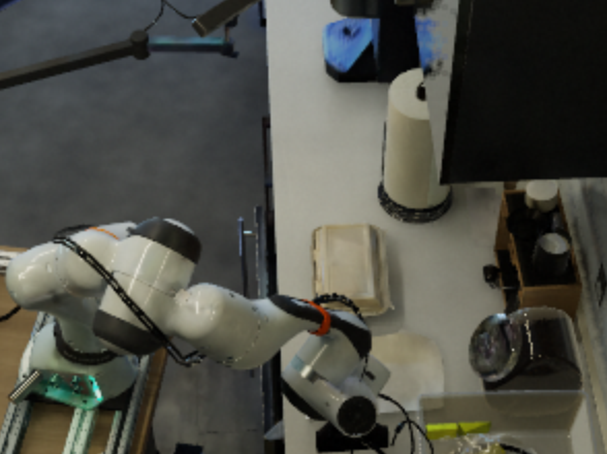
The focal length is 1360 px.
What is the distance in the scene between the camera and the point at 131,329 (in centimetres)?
205.2

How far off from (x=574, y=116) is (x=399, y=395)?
794 mm

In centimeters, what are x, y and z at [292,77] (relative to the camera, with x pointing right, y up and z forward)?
(-2.7, 35.7, 323.9)

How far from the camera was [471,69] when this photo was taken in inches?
79.69

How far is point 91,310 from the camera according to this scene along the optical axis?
8.034ft

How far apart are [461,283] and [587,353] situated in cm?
34.6

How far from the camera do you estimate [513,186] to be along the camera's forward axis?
2757 millimetres

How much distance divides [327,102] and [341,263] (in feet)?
1.754

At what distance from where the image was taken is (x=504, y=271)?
9.362 feet

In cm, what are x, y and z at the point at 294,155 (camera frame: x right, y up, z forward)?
(-2.1, 16.1, 308.2)

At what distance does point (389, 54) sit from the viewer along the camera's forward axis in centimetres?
314.8

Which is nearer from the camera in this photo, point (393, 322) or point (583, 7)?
point (583, 7)

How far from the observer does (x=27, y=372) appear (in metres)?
2.647

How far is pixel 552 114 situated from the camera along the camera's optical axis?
6.923 ft

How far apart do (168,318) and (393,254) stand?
920 mm

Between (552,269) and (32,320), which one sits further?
(32,320)

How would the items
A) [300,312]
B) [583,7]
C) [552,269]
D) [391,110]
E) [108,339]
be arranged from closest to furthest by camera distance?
1. [583,7]
2. [108,339]
3. [300,312]
4. [552,269]
5. [391,110]
